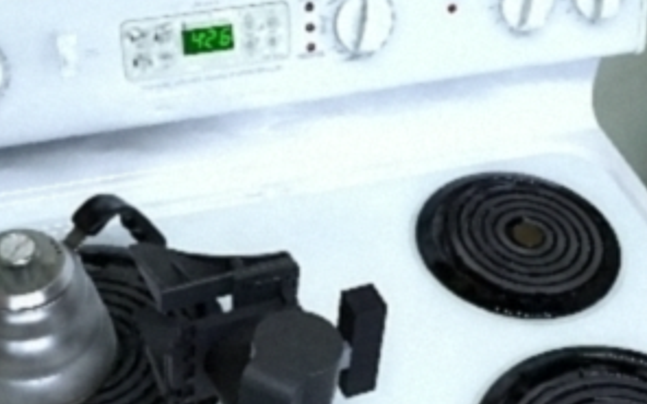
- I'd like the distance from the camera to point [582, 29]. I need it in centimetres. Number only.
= 115
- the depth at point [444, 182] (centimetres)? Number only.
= 120
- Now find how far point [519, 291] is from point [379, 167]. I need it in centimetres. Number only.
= 20
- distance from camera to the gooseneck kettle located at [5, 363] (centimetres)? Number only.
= 90
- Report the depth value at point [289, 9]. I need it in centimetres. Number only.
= 104
